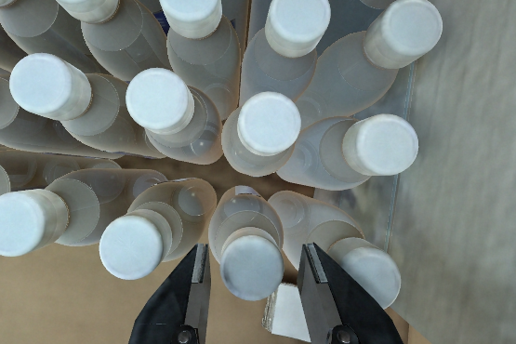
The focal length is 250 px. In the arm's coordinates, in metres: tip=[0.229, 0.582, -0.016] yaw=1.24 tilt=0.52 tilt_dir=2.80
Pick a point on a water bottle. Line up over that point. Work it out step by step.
Water bottle: at (295, 6)
Spot straight below the gripper: (249, 240)
Offset right in the picture ≈ 0.021 m
Offset up in the picture ≈ 0.130 m
Picture right, in the arm's axes = (cos(yaw), sin(yaw)) = (cos(1.24), sin(1.24)) = (0.325, 0.946)
Picture up, in the arm's axes = (-sin(yaw), cos(yaw)) = (-0.946, 0.325)
Move = offset right · picture right + offset up · picture up = 0.021 · (0.325, 0.946) + 0.130 · (-0.946, 0.325) = (-0.116, 0.062) m
Target = tip + move = (0.229, 0.582) + (-0.116, 0.062) = (0.113, 0.644) m
Length of the move = √((-0.116)² + 0.062²) = 0.132 m
Already lined up (within 0.02 m)? 0.132 ≥ 0.02, so no
